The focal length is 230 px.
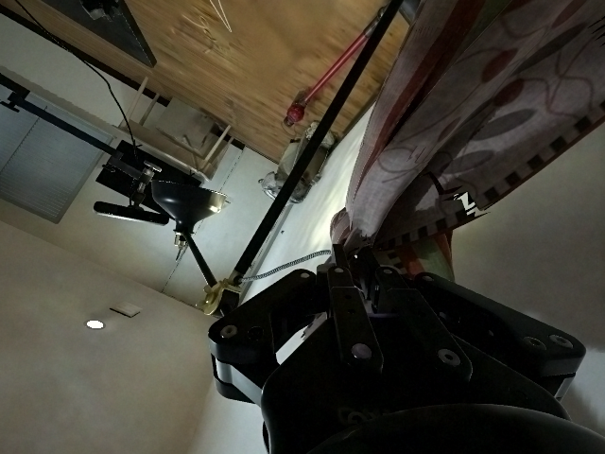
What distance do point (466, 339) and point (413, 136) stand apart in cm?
9.4

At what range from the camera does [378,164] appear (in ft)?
0.408

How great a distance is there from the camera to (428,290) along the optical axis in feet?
0.369

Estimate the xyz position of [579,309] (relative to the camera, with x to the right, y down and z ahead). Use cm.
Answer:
(19.9, 5.9, 16.8)

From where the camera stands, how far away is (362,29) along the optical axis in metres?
1.132

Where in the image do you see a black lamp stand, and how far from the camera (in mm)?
[181, 198], 600 mm

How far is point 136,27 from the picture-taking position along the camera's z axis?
47.9 cm

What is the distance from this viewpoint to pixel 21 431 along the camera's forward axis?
3.628 ft

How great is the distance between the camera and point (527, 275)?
0.208 meters

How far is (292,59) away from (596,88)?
5.785 ft

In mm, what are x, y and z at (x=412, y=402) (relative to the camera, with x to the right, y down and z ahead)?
(30, 47, 62)

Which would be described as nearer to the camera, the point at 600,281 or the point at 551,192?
the point at 600,281

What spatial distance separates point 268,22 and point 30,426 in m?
2.447

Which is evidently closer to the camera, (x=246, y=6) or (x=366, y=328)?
(x=366, y=328)

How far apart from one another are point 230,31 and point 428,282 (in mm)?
2018

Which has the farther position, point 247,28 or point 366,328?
point 247,28

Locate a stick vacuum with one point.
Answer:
[295,111]

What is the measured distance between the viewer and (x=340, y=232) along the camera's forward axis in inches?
7.16

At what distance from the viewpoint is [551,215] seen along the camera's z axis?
21.4 centimetres
